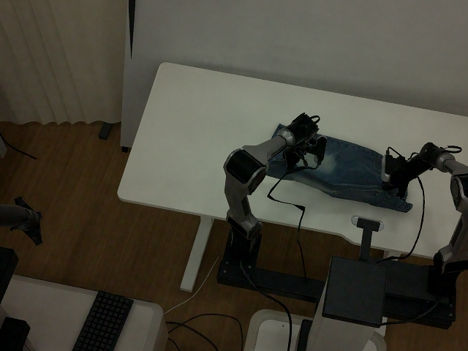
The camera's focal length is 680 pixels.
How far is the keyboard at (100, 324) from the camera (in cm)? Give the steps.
Actual size ~ 13.3 cm
Opposite edges: (86, 318), (120, 333)
Apparent size = sqrt((120 - 86)**2 + (333 - 318)**2) = 37 px
Distance from the camera = focal length * actual size / apparent size = 680 * 13.3 / 37 = 244.4 cm
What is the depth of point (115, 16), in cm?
266.2
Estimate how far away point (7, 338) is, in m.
2.020
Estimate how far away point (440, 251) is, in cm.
192.7
